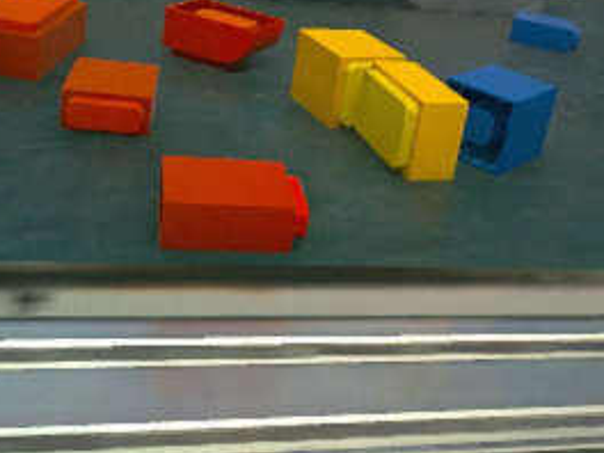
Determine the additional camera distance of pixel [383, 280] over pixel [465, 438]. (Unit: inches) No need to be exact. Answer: 2 in
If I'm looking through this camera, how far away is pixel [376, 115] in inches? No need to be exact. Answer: 13 in
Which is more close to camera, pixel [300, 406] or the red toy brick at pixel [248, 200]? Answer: Pixel [300, 406]
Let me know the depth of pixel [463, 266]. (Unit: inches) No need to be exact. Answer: 11 in
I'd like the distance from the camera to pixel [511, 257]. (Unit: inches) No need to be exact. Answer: 11 in
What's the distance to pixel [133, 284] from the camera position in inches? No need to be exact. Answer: 10 in
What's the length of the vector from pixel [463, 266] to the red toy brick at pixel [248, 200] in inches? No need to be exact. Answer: 3 in
